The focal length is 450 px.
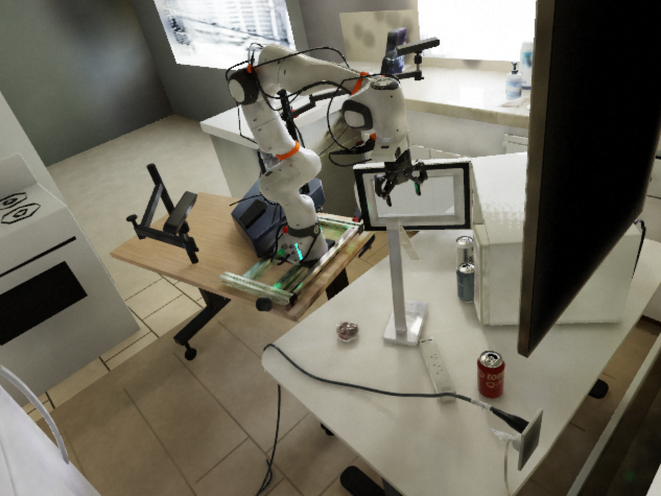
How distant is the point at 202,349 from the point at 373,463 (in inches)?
68.54

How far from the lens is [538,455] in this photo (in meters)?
1.02

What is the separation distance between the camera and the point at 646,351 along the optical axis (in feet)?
6.69

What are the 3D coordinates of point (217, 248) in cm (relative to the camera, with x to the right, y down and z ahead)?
(-50.6, 0.0, 202.9)

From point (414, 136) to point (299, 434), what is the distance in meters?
1.73

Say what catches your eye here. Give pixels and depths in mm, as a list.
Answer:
- wrapped snack (343, 333): 1395 mm
- red drink can (495, 367): 1089 mm
- white power strip (430, 355): 1268 mm
- soap bottle (515, 76): 2151 mm
- dark power cable (431, 395): 1058 mm
- white desk lamp (410, 326): 1392 mm

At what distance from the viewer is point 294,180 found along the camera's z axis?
1524 mm

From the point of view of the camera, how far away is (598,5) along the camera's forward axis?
466 mm

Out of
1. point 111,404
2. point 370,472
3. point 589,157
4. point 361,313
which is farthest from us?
point 111,404

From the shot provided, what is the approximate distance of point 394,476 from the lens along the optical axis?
1044 millimetres

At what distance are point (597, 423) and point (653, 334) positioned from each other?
0.60m

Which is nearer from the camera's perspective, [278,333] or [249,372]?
[249,372]

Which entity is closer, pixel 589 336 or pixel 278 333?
pixel 589 336

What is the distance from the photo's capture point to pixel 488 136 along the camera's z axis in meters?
2.26

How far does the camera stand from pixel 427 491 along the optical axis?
100.4cm

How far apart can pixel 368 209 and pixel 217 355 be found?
1315 millimetres

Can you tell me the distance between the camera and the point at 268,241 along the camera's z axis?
5.998 ft

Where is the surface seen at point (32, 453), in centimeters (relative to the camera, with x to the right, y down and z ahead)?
(-74.2, 51.3, 112.9)
